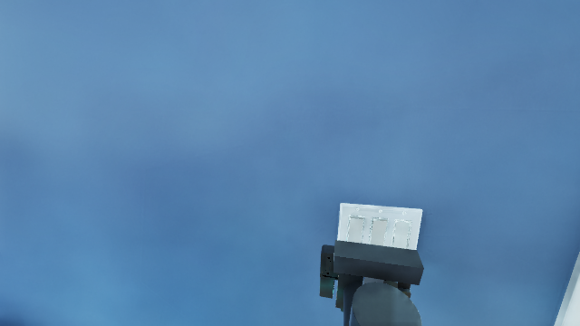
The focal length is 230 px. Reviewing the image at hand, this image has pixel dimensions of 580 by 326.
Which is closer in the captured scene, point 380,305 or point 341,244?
point 380,305

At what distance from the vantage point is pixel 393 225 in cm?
47.3

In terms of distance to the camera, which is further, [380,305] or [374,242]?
[374,242]

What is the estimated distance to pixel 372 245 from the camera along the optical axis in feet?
0.863

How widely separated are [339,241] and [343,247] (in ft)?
0.034

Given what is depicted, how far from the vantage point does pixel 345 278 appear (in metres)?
0.305

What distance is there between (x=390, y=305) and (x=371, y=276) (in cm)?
4.8

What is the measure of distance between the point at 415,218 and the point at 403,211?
0.091 feet

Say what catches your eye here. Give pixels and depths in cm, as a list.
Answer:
- switch paddle (402, 243): 47.4 cm
- wall light switch (376, 213): 47.2 cm

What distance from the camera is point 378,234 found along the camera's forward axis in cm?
48.0

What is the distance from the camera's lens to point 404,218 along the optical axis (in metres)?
0.465

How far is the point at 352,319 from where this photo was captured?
20.4 centimetres

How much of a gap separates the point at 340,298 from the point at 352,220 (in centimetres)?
18.0

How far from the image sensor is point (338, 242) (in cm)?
27.0

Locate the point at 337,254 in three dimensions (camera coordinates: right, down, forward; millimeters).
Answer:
(52, 101, 252)

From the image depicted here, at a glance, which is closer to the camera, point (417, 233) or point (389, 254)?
point (389, 254)

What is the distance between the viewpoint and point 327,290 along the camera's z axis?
355 mm

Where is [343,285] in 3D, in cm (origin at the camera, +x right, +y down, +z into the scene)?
(7.2, 16.7, 31.1)
